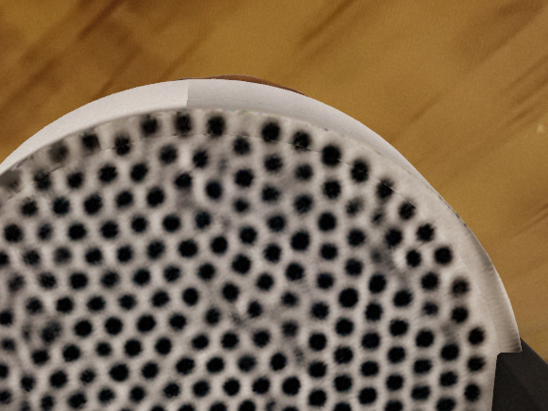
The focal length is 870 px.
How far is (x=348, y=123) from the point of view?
0.118 m

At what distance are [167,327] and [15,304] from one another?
0.019m

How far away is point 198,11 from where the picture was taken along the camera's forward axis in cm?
28.3

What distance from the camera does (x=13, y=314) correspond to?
0.108 meters

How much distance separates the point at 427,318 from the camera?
0.369 ft

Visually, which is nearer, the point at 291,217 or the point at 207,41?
the point at 291,217

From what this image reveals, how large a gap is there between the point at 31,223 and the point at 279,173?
0.101ft

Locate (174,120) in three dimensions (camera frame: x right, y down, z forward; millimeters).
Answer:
(-12, -10, 103)

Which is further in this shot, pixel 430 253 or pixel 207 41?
pixel 207 41

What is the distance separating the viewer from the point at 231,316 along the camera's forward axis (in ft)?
0.362

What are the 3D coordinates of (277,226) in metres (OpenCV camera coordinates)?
(0.000, 0.003, 0.107)

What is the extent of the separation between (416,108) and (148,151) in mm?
199

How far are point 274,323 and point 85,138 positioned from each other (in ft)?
0.109

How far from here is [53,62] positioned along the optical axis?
1.005 ft

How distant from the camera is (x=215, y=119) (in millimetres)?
103

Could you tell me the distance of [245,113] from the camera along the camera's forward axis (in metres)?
0.103

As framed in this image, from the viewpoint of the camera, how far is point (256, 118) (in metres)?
0.103

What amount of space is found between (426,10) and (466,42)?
16mm

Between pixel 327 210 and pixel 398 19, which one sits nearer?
pixel 327 210

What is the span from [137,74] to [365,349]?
0.209 metres

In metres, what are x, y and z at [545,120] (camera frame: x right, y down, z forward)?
(0.086, -0.027, 0.285)
